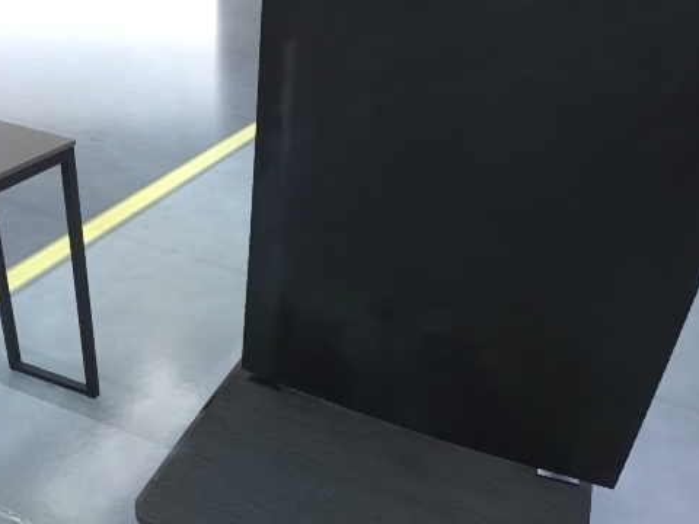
How far is the spot at pixel (337, 85) from where the picture was taken, in centimeters? Round it. Say it as you would aloud.
One hundred twenty-three centimetres
how far away is the spot at pixel (306, 272) from the camera in this shot
I need it in centimeters. Round it. Say it as you would aloud.
One hundred forty-two centimetres
Estimate depth: the spot at pixel (264, 191). I need it in centimeters. Round it. Say it as you would aloud.
One hundred thirty-eight centimetres
For the log: distance between the spot at pixel (543, 239) and the spot at pixel (306, 272), in centimeters? Round it. Say it as you would aloud.
Forty-five centimetres
Tell me how far it is between the spot at pixel (407, 236) and the spot at pixel (436, 332). I need it in centimeters. Round it. Say it as you would aloud.
Nineteen centimetres
Find the depth of the spot at pixel (358, 284). I need it in centimeters. Round it. Say it as you would aloud.
One hundred thirty-eight centimetres
